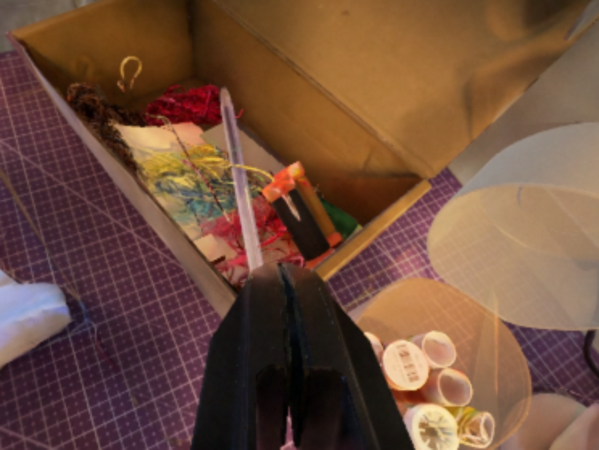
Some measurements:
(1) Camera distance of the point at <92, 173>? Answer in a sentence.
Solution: The distance between the lens and the point at <92, 173> is 21.2 centimetres.
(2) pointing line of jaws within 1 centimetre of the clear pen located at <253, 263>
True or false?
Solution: false
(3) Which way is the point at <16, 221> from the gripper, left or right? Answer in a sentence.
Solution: Relative to the end effector, the point at <16, 221> falls on the left.
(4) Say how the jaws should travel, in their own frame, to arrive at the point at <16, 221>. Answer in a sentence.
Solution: Move the gripper 15.5 centimetres to the left, 2.3 centimetres down and 8.8 centimetres forward.
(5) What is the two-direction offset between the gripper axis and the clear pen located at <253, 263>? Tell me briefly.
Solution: Shift 0.9 centimetres to the left and 3.1 centimetres down.
